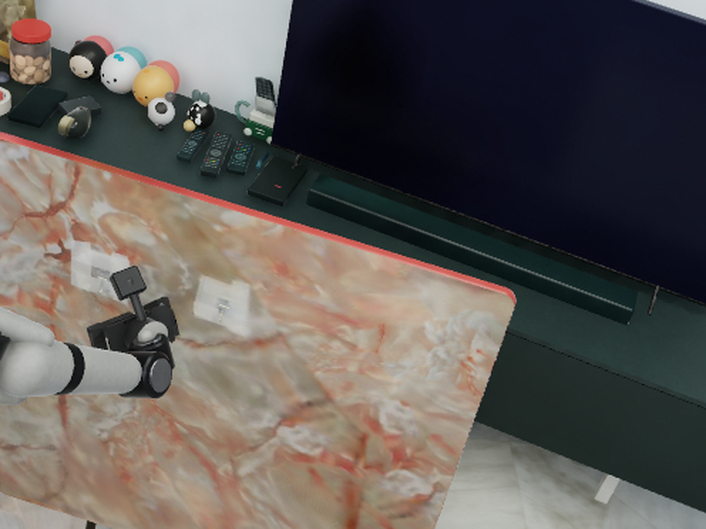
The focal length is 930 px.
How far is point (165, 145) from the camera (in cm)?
250.9
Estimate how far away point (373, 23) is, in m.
2.261
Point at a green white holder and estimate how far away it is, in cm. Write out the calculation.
Location: (264, 103)
Edge pixels: (251, 136), (260, 77)
Apparent size = sqrt((260 - 251)^2 + (136 - 77)^2) = 60 px
Actual size: about 17.1 cm
Depth = focal length * actual size / apparent size = 930 * 17.1 / 60 = 265.1 cm
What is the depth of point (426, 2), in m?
2.190
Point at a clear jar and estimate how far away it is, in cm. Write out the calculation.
Location: (32, 56)
Edge pixels: (29, 18), (29, 84)
Apparent size = 84 - 18 = 66 px
Actual size: about 18.1 cm
Depth = focal length * actual size / apparent size = 930 * 18.1 / 66 = 255.0 cm
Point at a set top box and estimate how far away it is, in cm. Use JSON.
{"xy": [275, 188], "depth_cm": 242.8}
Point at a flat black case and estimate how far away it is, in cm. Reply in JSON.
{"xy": [27, 108], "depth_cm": 246.9}
